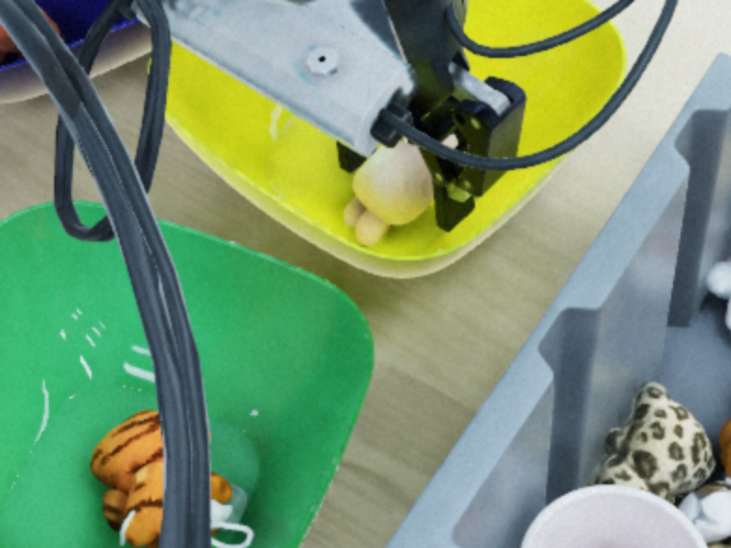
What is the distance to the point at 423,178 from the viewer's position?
990 mm

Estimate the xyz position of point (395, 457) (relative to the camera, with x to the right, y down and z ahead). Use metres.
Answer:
(0.014, 0.087, 0.938)

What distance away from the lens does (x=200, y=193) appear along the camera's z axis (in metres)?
1.023

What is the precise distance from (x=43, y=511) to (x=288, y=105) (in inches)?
9.24

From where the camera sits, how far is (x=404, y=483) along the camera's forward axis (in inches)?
36.63

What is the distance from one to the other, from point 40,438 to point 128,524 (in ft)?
0.290

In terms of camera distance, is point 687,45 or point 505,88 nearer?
point 505,88

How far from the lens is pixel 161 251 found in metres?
0.341

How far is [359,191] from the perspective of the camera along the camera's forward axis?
39.18 inches

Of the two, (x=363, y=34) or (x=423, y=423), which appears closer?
(x=363, y=34)

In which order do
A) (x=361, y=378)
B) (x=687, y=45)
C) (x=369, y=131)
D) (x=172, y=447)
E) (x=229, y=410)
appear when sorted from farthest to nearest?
(x=687, y=45) → (x=229, y=410) → (x=361, y=378) → (x=369, y=131) → (x=172, y=447)

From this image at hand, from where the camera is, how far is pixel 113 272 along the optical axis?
3.065 feet

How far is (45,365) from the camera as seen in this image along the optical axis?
3.088 ft

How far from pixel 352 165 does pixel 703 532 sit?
10.54 inches

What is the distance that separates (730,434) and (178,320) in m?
0.607

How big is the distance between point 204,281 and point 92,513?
0.118 m

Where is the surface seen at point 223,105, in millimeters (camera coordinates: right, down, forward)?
(-72, -86, 1014)

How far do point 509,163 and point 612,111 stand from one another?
0.045 meters

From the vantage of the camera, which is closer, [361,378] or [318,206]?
[361,378]

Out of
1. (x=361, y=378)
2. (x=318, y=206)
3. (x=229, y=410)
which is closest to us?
(x=361, y=378)

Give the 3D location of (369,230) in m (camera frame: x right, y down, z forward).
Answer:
(0.002, -0.021, 0.993)

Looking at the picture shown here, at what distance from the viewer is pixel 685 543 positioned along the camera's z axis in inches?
31.99

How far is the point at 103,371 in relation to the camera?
95.1 centimetres
